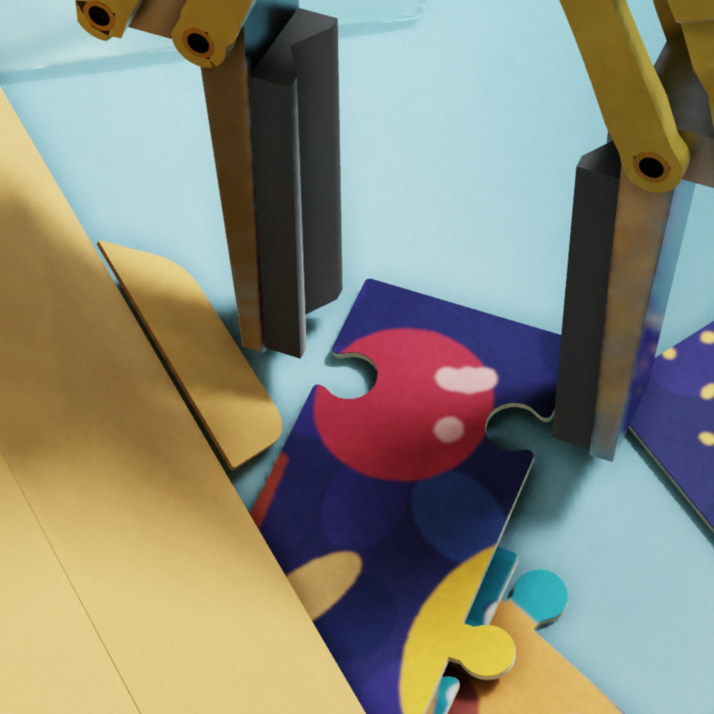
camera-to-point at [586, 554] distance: 40.6 cm
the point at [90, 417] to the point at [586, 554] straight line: 9.6 cm
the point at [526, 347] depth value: 42.1 cm
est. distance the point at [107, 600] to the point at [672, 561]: 11.4 cm
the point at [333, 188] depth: 40.3 cm
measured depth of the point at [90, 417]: 38.3 cm
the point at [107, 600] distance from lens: 34.8 cm
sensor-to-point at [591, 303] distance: 37.1 cm
